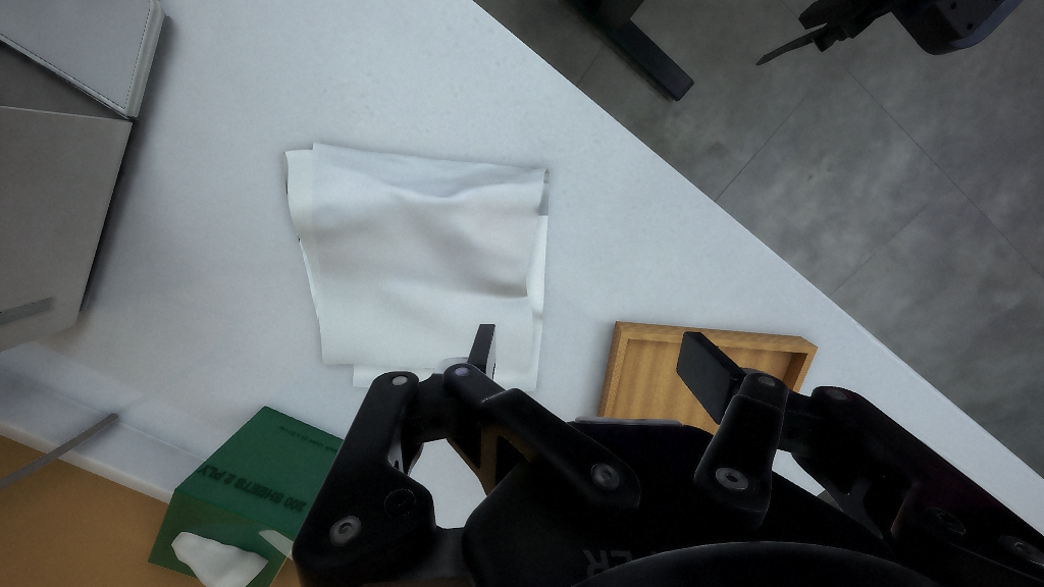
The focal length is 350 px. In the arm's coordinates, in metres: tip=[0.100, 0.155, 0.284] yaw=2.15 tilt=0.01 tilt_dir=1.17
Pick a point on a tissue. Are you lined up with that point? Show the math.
Tissue: pixel (228, 565)
Where the gripper would land: (550, 246)
Error right in the picture ~ -0.290 m
Error up in the picture ~ -0.280 m
Picture right, in the arm's axes = (cos(yaw), sin(yaw)) = (cos(2.15), sin(2.15)) = (-0.547, 0.837)
Picture up, in the arm's axes = (-sin(yaw), cos(yaw)) = (-0.837, -0.547)
Move = error right * picture right + error up * picture up = -0.290 * (-0.547, 0.837) + (-0.280) * (-0.837, -0.547) = (0.393, -0.090) m
Goal = tip + move = (0.100, 0.155) + (0.393, -0.090) = (0.493, 0.065) m
Length of the move = sqrt(0.393**2 + (-0.090)**2) = 0.403 m
Lined up (within 0.02 m)? 0.403 >= 0.02, so no
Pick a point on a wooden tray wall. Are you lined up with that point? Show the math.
Wooden tray wall: pixel (673, 331)
Where the gripper would land: (550, 246)
Error right in the picture ~ 0.135 m
Error up in the picture ~ -0.084 m
Picture right, in the arm's axes = (cos(yaw), sin(yaw)) = (cos(2.15), sin(2.15)) = (-0.547, 0.837)
Picture up, in the arm's axes = (-sin(yaw), cos(yaw)) = (-0.837, -0.547)
Move = error right * picture right + error up * picture up = 0.135 * (-0.547, 0.837) + (-0.084) * (-0.837, -0.547) = (-0.004, 0.159) m
Goal = tip + move = (0.100, 0.155) + (-0.004, 0.159) = (0.096, 0.314) m
Length of the move = sqrt((-0.004)**2 + 0.159**2) = 0.159 m
Lined up (within 0.02 m)? 0.159 >= 0.02, so no
